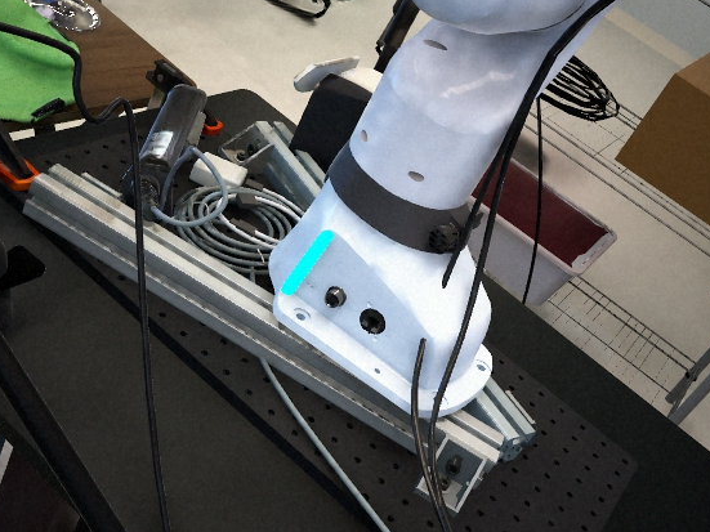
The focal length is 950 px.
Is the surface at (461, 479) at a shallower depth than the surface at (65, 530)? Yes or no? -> Yes
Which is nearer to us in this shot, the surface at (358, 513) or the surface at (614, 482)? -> The surface at (358, 513)
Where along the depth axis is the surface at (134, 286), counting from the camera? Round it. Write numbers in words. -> Eighty-one centimetres
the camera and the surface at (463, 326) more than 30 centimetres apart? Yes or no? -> Yes
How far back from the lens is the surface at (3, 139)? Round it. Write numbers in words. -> Eighty-four centimetres
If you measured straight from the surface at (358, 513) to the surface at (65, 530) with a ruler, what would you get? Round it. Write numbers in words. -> Seventy-seven centimetres
